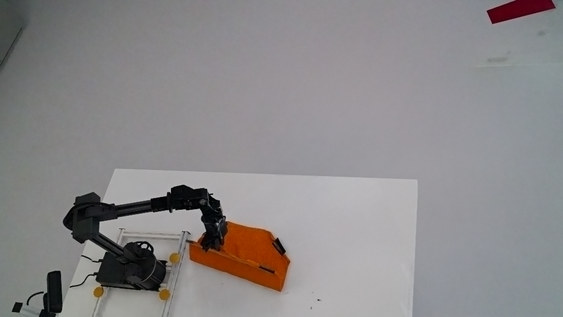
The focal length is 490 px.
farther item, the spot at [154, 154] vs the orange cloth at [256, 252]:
The spot at [154, 154]
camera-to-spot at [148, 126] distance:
2.76 meters
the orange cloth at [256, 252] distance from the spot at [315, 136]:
1.14 meters
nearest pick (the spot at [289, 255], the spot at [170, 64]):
The spot at [289, 255]
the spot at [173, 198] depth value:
1.10 meters
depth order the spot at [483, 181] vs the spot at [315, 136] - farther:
The spot at [315, 136]
